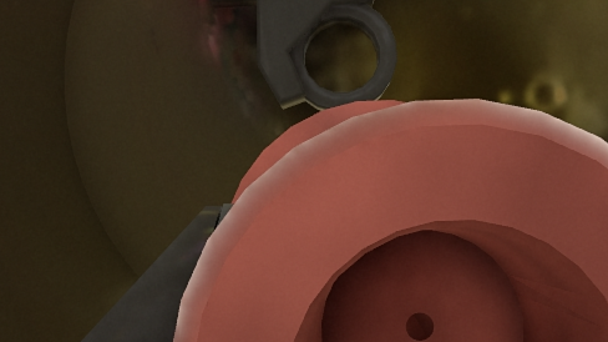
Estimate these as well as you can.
Say the depth of the point at (x=515, y=8).
Options: 32.2 centimetres | 22.6 centimetres
Answer:
22.6 centimetres
How distant is the point at (x=427, y=265) from the point at (x=218, y=200)?
Options: 16.3 centimetres | 11.1 centimetres
Answer:
16.3 centimetres
The point at (x=188, y=106) vs the point at (x=297, y=291): how much deeper into the scene is the first?
Options: 18.2 centimetres | 12.6 centimetres
Answer:
18.2 centimetres
Estimate depth: the point at (x=50, y=155).
Options: 13.1 centimetres | 21.3 centimetres
Answer:
21.3 centimetres
